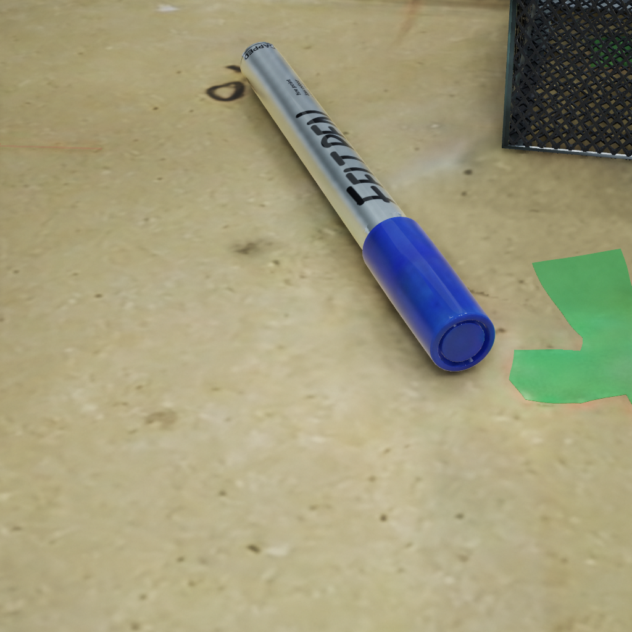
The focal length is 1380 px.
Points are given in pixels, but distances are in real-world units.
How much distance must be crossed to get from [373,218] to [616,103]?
0.087 meters

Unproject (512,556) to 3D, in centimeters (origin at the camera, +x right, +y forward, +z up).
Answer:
(3.9, 27.0, -4.7)

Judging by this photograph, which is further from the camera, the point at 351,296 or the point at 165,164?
the point at 165,164

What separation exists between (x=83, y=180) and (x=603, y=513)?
18.9 cm

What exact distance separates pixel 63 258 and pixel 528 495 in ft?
0.476

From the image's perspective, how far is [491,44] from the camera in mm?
460

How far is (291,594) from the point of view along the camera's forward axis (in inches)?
10.39

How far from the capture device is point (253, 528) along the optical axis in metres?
0.279

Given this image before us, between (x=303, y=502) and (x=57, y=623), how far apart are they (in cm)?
5.6

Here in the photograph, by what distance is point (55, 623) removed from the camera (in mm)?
260

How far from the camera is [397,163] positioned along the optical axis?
397mm

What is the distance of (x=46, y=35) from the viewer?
47.9cm

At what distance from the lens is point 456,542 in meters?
0.274

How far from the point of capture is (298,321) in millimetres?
336

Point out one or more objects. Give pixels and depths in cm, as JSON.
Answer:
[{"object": "black mesh basket", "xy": [535, 21], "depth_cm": 46.8}, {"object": "blue capped marker pen", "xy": [327, 162], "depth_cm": 37.2}]

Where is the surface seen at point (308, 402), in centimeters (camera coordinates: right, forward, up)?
(-0.2, 31.1, -1.9)

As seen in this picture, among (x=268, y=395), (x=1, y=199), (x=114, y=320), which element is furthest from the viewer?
(x=1, y=199)
